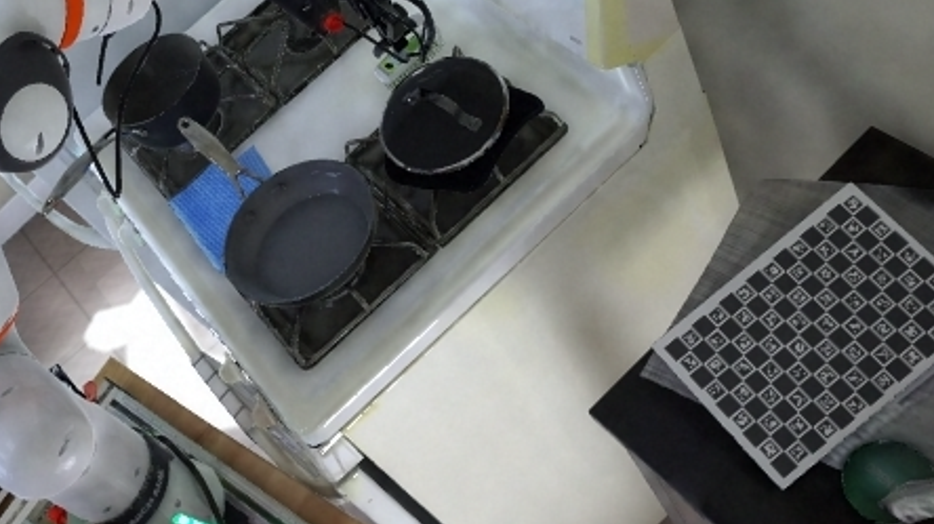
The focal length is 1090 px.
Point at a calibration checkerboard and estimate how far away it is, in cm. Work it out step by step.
Position in the image: (825, 316)
Opposite edges: (715, 418), (922, 246)
Size in the image = √((922 - 715)² + (418 - 246)²) = 269 px
Physical size ≈ 29.8 cm
Depth = focal length × physical size / size in the image = 1090 × 29.8 / 269 = 120.8 cm
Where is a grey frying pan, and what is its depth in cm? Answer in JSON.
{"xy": [318, 245], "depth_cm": 136.2}
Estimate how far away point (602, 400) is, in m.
1.303
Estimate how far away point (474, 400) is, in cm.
139.5
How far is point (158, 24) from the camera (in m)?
1.141
